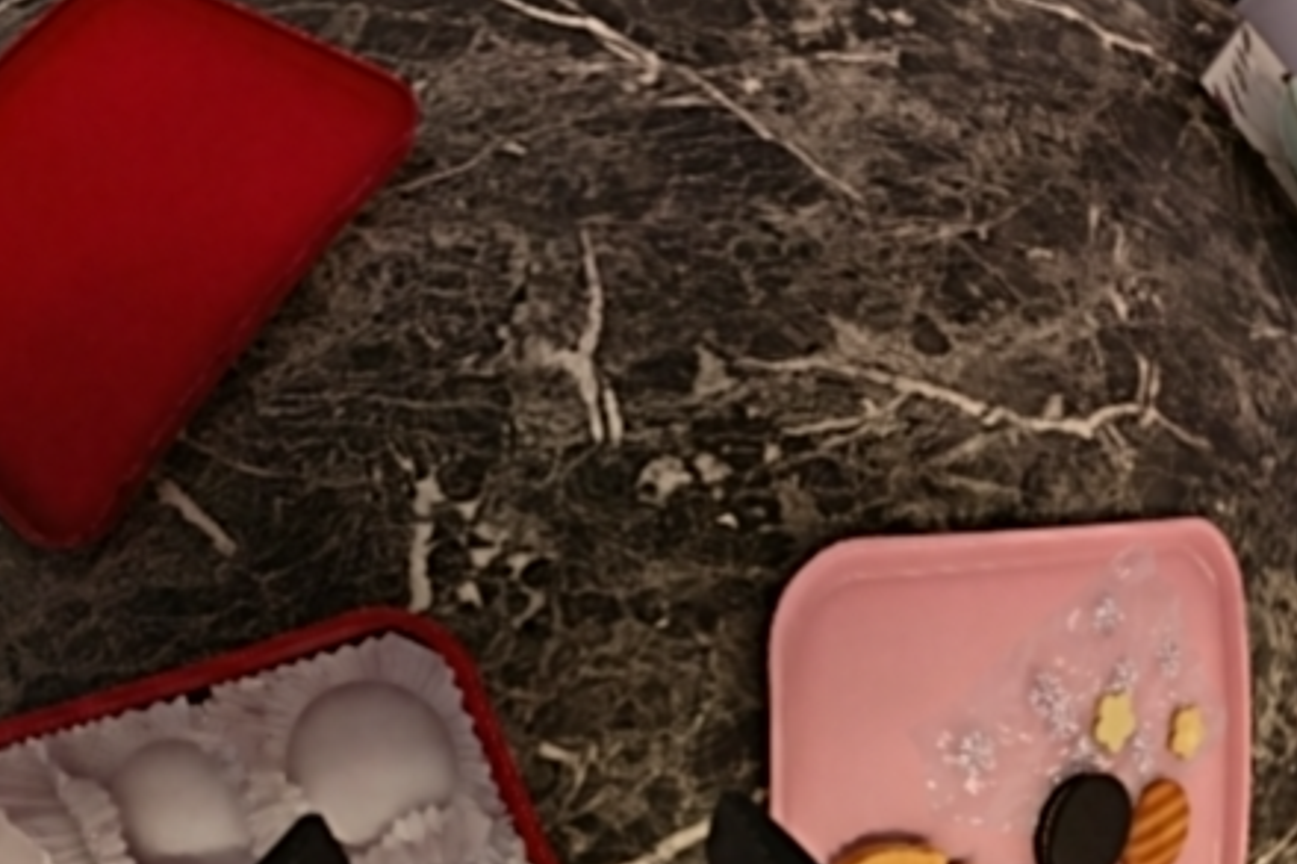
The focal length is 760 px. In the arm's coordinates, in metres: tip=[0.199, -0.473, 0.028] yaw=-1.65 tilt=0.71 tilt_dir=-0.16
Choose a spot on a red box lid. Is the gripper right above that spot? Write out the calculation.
Red box lid: pixel (104, 266)
Where the gripper would land: (511, 790)
Error right in the image ≈ -0.129 m
Error up in the image ≈ 0.145 m
Image right, in the arm's axes = (cos(yaw), sin(yaw)) = (cos(-1.65), sin(-1.65)) = (-0.079, -0.997)
Image up, in the arm's axes = (-sin(yaw), cos(yaw)) = (0.997, -0.079)
Move = error right · image right + error up · image up = -0.129 · (-0.079, -0.997) + 0.145 · (0.997, -0.079) = (0.155, 0.117) m
Target = tip + move = (0.199, -0.473) + (0.155, 0.117) = (0.354, -0.356) m
Length of the move = √(0.155² + 0.117²) = 0.194 m
Lined up (within 0.02 m)? 0.194 ≥ 0.02, so no
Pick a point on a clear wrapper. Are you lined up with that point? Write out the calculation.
Clear wrapper: pixel (988, 768)
Where the gripper would land: (511, 790)
Error right in the image ≈ 0.147 m
Error up in the image ≈ -0.024 m (measured parallel to the ground, though from here the point appears above the landing spot)
Image right, in the arm's axes = (cos(yaw), sin(yaw)) = (cos(-1.65), sin(-1.65)) = (-0.079, -0.997)
Image up, in the arm's axes = (-sin(yaw), cos(yaw)) = (0.997, -0.079)
Move = error right · image right + error up · image up = 0.147 · (-0.079, -0.997) + (-0.024) · (0.997, -0.079) = (-0.036, -0.145) m
Target = tip + move = (0.199, -0.473) + (-0.036, -0.145) = (0.163, -0.618) m
Length of the move = √((-0.036)² + (-0.145)²) = 0.149 m
Lined up (within 0.02 m)? 0.149 ≥ 0.02, so no
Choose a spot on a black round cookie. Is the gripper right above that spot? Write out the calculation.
Black round cookie: pixel (1080, 853)
Where the gripper would land: (511, 790)
Error right in the image ≈ 0.180 m
Error up in the image ≈ -0.062 m
Image right, in the arm's axes = (cos(yaw), sin(yaw)) = (cos(-1.65), sin(-1.65)) = (-0.079, -0.997)
Image up, in the arm's axes = (-sin(yaw), cos(yaw)) = (0.997, -0.079)
Move = error right · image right + error up · image up = 0.180 · (-0.079, -0.997) + (-0.062) · (0.997, -0.079) = (-0.076, -0.175) m
Target = tip + move = (0.199, -0.473) + (-0.076, -0.175) = (0.123, -0.648) m
Length of the move = √((-0.076)² + (-0.175)²) = 0.191 m
Lined up (within 0.02 m)? 0.191 ≥ 0.02, so no
